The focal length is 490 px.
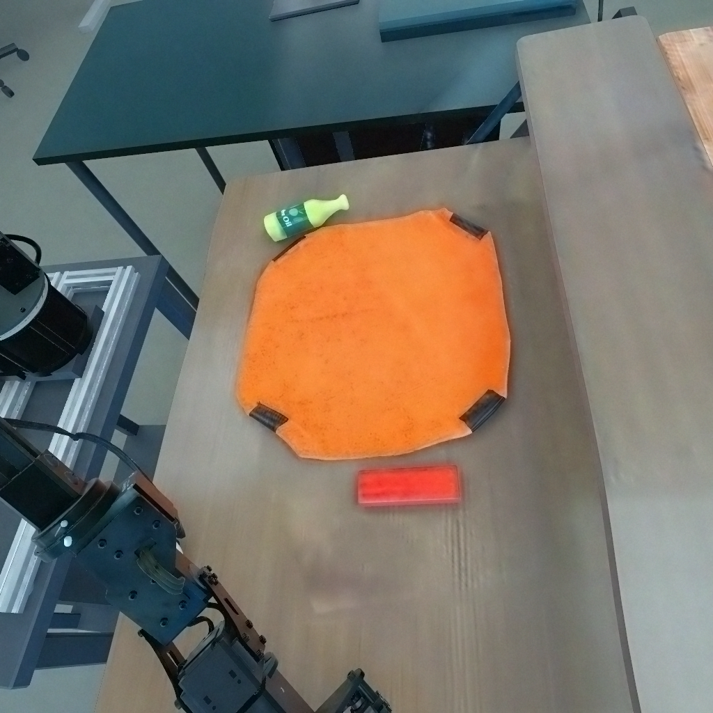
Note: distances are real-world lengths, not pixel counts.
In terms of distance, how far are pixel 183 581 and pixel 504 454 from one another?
0.908 ft

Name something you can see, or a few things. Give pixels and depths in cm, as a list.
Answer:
- red block (377, 488): 42.1 cm
- orange cloth (339, 381): 49.5 cm
- yellow green bottle (303, 220): 58.6 cm

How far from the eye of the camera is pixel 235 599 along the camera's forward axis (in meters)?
0.417

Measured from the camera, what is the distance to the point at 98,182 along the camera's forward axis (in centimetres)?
110.6

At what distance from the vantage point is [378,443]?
0.453 m

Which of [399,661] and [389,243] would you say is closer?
[399,661]

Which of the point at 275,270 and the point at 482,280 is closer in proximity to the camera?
the point at 482,280

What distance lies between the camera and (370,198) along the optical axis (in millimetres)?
615

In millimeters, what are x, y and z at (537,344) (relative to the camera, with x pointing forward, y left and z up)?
(469, -174, 12)

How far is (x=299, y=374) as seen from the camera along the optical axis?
0.510 meters

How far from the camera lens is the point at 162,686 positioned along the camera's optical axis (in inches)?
15.62

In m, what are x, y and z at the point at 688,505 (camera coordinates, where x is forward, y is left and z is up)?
(0.266, -0.181, -0.082)

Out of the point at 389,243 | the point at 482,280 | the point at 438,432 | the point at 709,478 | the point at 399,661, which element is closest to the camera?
the point at 709,478

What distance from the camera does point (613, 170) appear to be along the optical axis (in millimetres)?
389

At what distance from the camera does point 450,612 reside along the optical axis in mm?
377

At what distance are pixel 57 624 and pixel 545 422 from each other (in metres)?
1.041

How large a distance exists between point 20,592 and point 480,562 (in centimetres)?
40.5

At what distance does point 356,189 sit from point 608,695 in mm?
562
